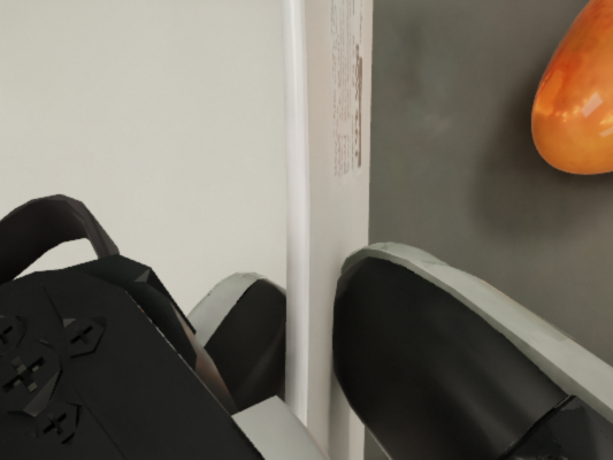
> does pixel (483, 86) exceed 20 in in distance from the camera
No.
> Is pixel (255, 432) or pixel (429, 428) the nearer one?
Pixel (255, 432).
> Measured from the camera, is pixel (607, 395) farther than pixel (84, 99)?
No.
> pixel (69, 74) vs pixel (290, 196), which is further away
Pixel (69, 74).
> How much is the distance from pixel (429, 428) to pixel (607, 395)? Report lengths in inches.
1 in.
